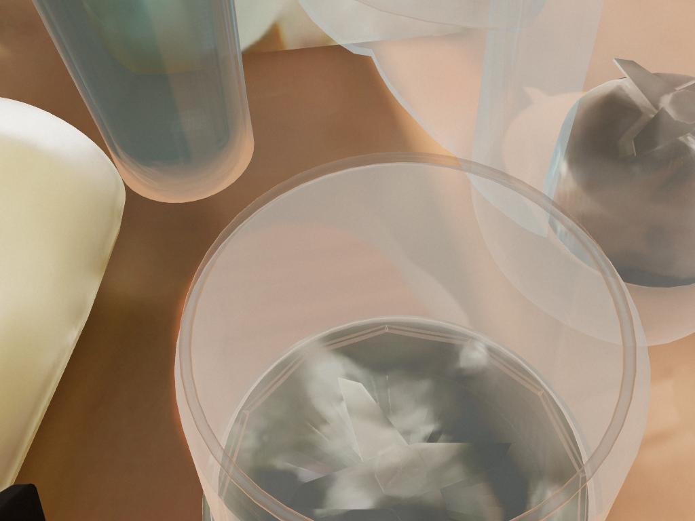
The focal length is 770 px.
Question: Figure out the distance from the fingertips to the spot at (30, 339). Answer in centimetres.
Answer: 11.8

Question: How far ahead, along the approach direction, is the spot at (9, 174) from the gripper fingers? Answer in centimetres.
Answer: 10.5

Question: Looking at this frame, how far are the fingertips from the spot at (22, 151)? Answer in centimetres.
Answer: 14.6

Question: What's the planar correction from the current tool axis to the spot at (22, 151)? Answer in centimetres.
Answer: left 9.2; up 1.6

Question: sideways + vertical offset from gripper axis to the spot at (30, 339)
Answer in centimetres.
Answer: left 8.4; down 2.2

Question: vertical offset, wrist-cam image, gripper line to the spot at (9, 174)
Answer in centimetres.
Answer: up 1.2

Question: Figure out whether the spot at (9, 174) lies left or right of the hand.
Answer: left

